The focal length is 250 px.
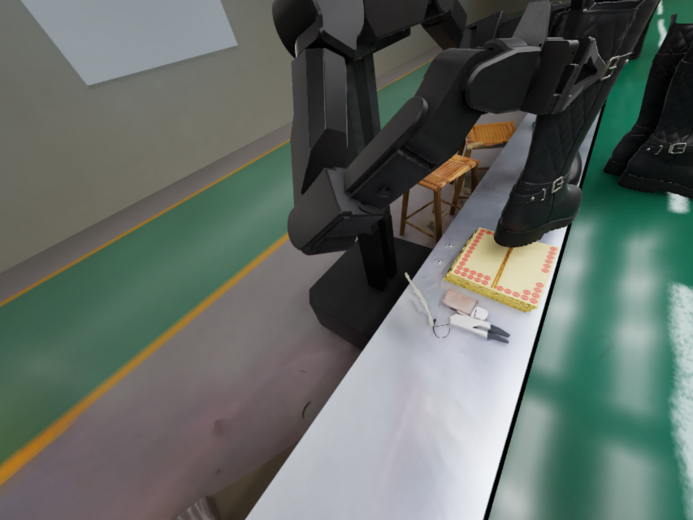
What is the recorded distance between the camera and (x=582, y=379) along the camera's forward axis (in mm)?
382

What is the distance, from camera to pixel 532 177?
38.5cm

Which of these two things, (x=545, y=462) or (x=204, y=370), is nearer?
(x=545, y=462)

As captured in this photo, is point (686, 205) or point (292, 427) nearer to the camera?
point (686, 205)

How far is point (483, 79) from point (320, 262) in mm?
1597

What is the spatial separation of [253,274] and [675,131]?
1980mm

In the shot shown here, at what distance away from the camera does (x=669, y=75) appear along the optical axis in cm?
54.2

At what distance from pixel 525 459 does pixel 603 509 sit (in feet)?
0.268

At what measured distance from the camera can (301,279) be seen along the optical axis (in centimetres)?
171.6

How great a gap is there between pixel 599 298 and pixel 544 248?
13.0cm

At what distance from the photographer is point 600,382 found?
375 millimetres

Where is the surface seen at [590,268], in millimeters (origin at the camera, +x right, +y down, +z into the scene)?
(516, 18, 513)

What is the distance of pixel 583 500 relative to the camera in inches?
11.73

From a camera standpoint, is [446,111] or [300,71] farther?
[300,71]

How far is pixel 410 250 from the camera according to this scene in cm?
135.7

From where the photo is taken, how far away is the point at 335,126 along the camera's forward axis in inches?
17.02

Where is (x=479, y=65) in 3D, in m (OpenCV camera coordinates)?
(0.130, -0.190, 0.240)
